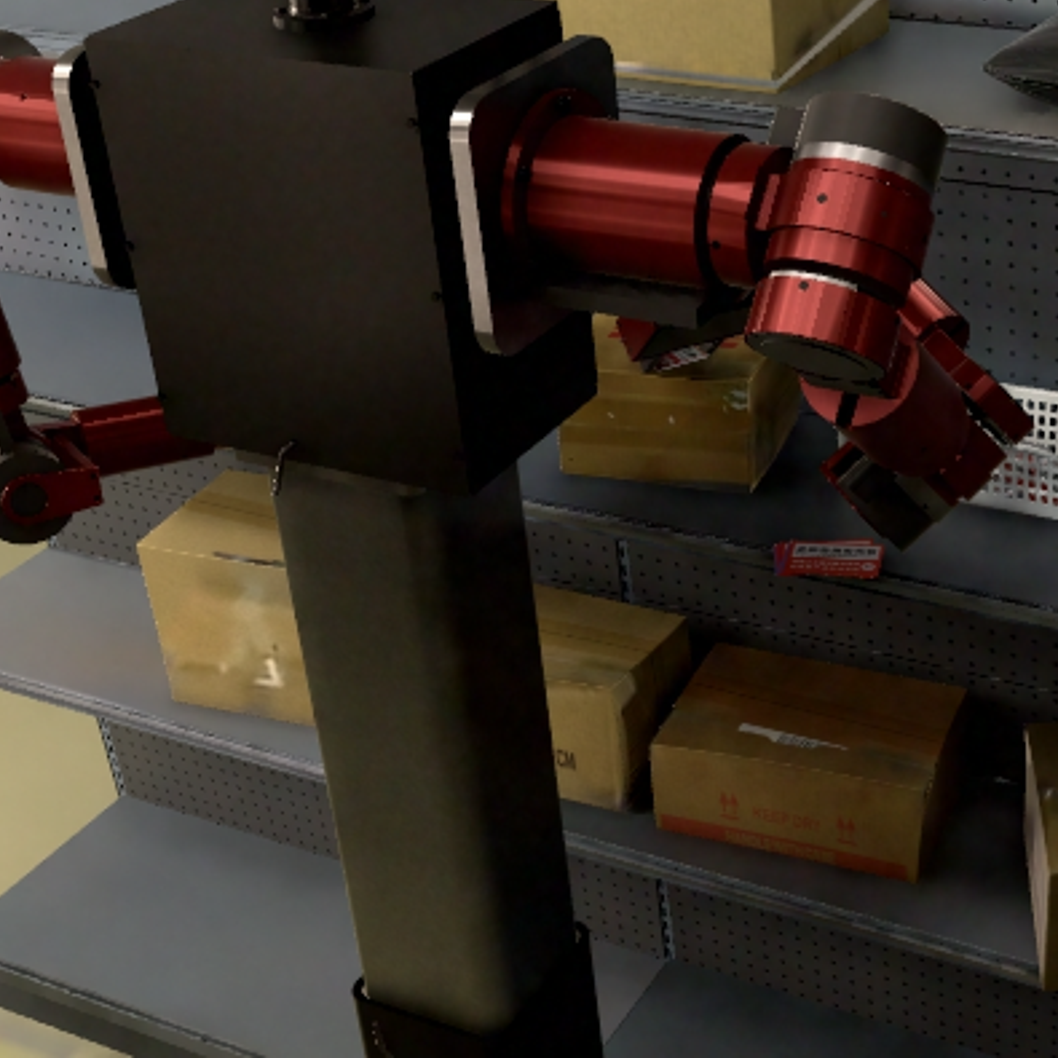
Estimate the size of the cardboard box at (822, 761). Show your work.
Actual size ≈ 34.3 cm
Endpoints: (659, 729), (961, 790)
Size in the image = √((961 - 659)² + (790 - 729)²) = 308 px
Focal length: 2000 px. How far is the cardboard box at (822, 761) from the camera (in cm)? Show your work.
Depth = focal length × actual size / size in the image = 2000 × 34.3 / 308 = 222.7 cm
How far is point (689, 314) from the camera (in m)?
1.343
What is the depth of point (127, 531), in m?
2.790
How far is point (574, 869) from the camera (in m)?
2.710
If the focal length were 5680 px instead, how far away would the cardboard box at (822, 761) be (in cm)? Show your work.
Depth = focal length × actual size / size in the image = 5680 × 34.3 / 308 = 632.5 cm
